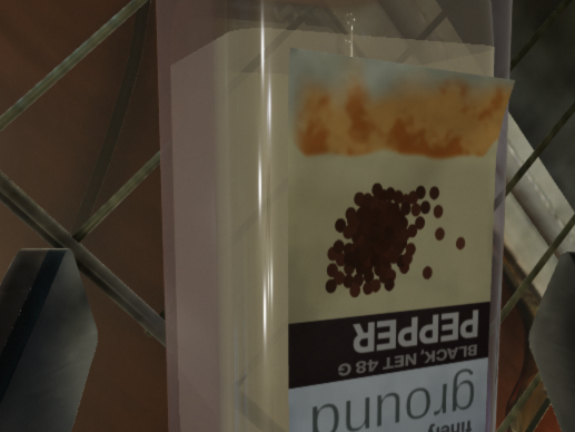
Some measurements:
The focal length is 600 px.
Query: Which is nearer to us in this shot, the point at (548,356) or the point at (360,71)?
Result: point at (360,71)
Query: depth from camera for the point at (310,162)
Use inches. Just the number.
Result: 2.7
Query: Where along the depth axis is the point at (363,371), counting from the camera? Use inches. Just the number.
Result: 3.0
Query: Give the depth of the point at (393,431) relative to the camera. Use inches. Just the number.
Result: 3.1
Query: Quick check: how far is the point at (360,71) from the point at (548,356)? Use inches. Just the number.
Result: 2.1
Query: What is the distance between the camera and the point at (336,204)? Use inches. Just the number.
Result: 2.8
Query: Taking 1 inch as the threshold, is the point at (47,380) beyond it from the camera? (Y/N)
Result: Y.
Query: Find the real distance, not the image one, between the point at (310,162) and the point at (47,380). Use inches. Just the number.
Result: 1.7
